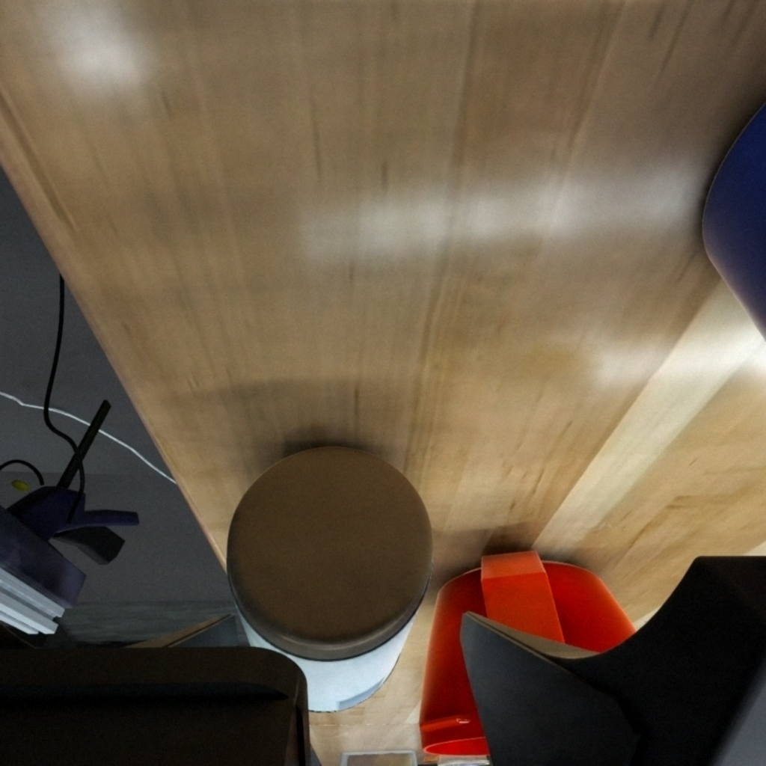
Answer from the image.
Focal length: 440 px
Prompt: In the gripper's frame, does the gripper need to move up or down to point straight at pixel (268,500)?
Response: up

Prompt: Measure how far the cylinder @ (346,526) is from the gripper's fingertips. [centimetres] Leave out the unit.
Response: 3.3

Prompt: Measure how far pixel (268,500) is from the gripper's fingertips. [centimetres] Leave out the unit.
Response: 4.9

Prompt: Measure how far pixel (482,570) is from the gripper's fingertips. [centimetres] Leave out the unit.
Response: 10.1

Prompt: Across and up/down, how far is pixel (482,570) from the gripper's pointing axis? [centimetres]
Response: 6.4 right and 4.4 down

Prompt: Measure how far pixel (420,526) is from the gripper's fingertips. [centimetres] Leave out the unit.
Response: 4.0

